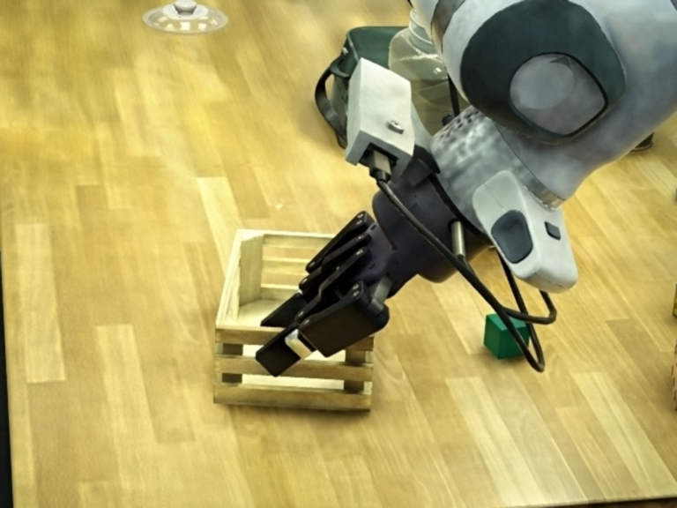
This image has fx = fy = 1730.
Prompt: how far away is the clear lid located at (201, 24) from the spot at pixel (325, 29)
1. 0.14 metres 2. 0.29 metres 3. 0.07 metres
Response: 1.

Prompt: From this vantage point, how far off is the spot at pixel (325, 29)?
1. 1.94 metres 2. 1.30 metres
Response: 1.

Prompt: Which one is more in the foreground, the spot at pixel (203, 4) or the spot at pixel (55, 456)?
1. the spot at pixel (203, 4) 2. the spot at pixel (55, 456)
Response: 2.

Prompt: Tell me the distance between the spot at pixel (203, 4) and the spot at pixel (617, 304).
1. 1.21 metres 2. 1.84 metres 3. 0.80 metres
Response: 3.

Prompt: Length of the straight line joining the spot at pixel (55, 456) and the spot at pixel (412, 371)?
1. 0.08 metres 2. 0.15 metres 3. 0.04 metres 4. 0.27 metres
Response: 4.

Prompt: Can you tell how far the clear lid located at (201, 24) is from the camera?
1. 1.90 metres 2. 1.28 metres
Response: 1.

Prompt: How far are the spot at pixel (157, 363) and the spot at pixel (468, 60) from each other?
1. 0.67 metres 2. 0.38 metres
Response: 2.

